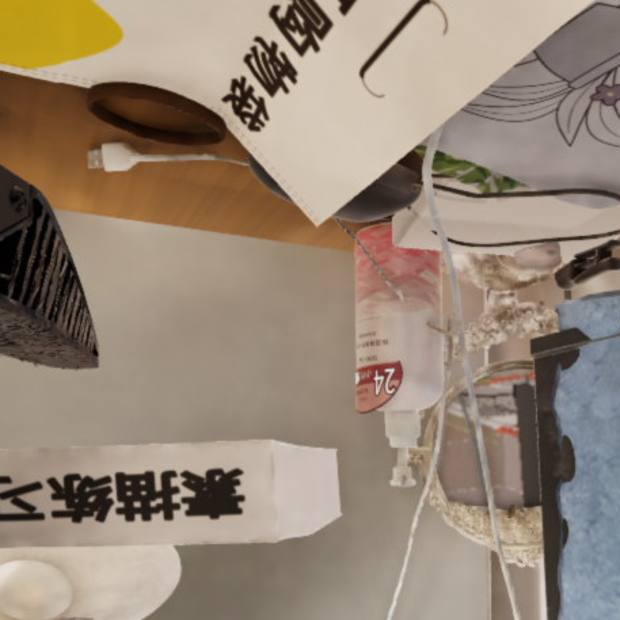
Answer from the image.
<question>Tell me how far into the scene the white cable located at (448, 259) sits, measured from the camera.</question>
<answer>around 47.0 cm</answer>
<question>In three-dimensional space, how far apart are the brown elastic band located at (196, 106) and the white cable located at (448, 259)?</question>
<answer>around 17.7 cm</answer>
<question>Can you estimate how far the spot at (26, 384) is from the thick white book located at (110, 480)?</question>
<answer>around 38.2 cm</answer>
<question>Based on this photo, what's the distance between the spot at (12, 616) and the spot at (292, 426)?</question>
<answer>around 37.5 cm</answer>
